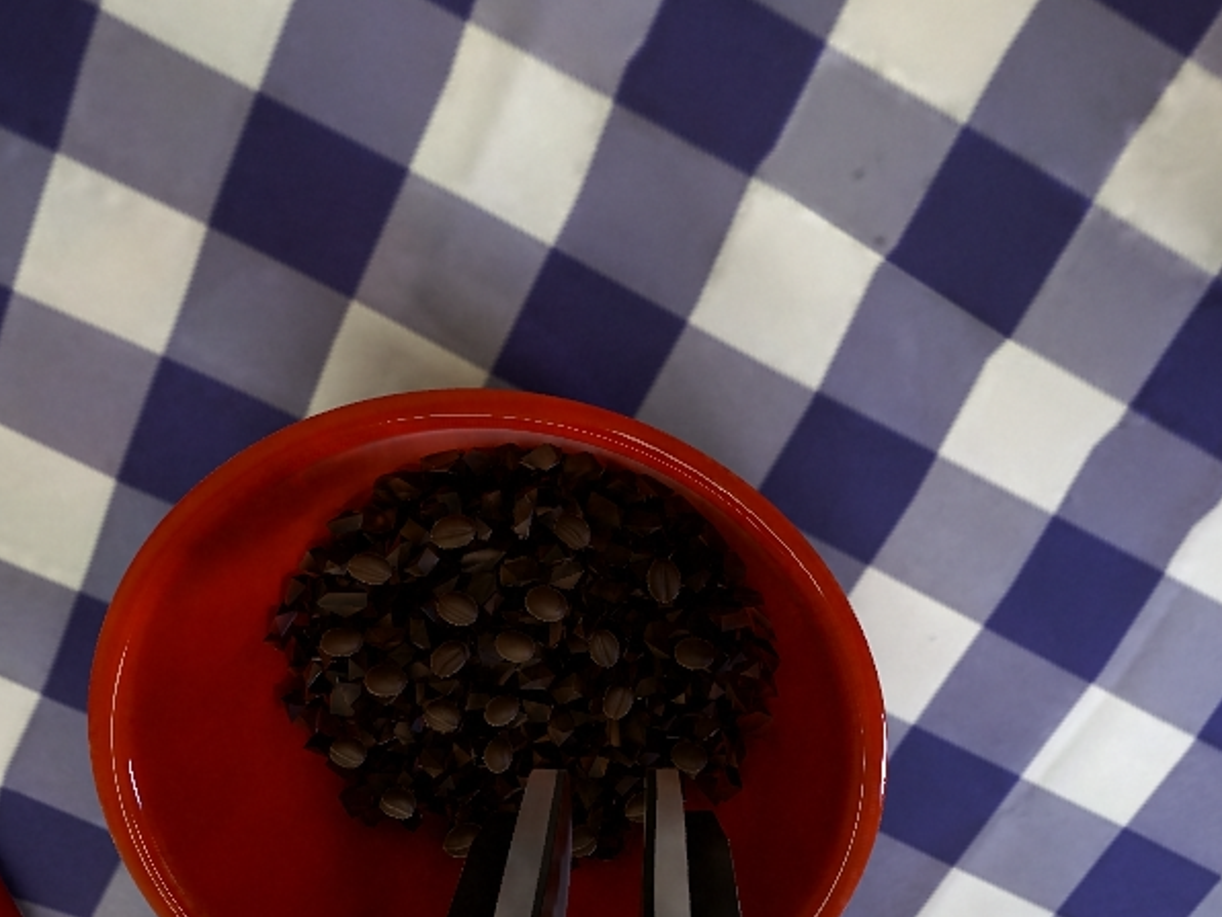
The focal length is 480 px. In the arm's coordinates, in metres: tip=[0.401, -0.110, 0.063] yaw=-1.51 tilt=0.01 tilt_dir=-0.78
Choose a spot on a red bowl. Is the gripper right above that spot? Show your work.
Red bowl: pixel (171, 788)
Spot straight below the gripper: (614, 687)
Offset right in the picture ≈ -0.097 m
Offset up in the picture ≈ -0.013 m
Picture right, in the arm's axes = (cos(yaw), sin(yaw)) = (cos(-1.51), sin(-1.51)) = (0.061, -0.998)
Picture up, in the arm's axes = (-sin(yaw), cos(yaw)) = (0.998, 0.061)
Move = offset right · picture right + offset up · picture up = -0.097 · (0.061, -0.998) + (-0.013) · (0.998, 0.061) = (-0.019, 0.096) m
Goal = tip + move = (0.401, -0.110) + (-0.019, 0.096) = (0.382, -0.014) m
Length of the move = √((-0.019)² + 0.096²) = 0.098 m
Lined up (within 0.02 m)? 0.098 ≥ 0.02, so no
